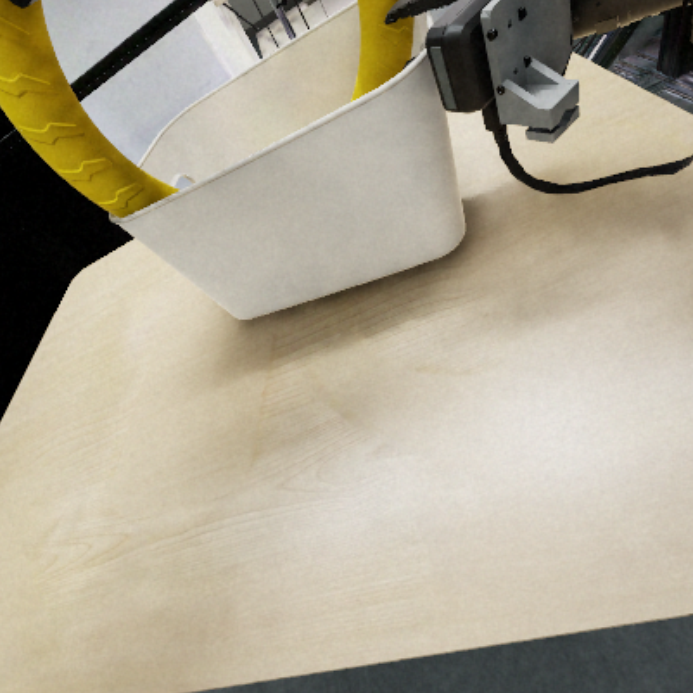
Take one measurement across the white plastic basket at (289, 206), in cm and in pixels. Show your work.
True size: about 23.0 cm
Edge pixels: (253, 63), (329, 293)
Size in pixels = sqrt((329 - 253)^2 + (293 - 63)^2) = 242 px
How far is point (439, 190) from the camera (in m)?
0.257
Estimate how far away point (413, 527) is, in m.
0.208
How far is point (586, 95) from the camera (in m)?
0.338
